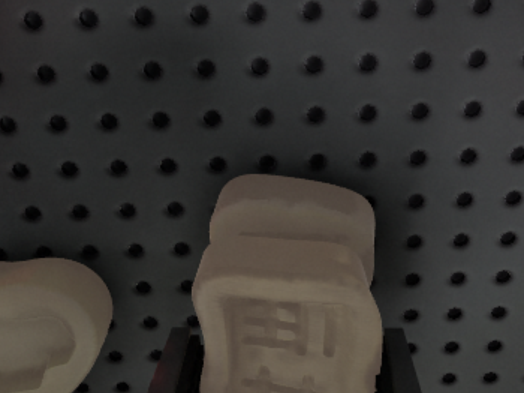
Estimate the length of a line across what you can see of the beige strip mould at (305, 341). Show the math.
Physical size ~ 3.7 cm
Endpoints: (205, 341), (381, 341)
Apparent size = 381 - 205 = 176 px
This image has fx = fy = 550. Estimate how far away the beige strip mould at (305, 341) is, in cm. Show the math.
Depth = focal length * physical size / apparent size = 550 * 3.7 / 176 = 11.6 cm
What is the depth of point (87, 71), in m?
0.134
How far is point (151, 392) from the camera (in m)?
0.112
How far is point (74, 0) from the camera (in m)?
0.127
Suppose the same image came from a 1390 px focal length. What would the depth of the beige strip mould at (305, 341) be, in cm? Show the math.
Depth = focal length * physical size / apparent size = 1390 * 3.7 / 176 = 29.2 cm
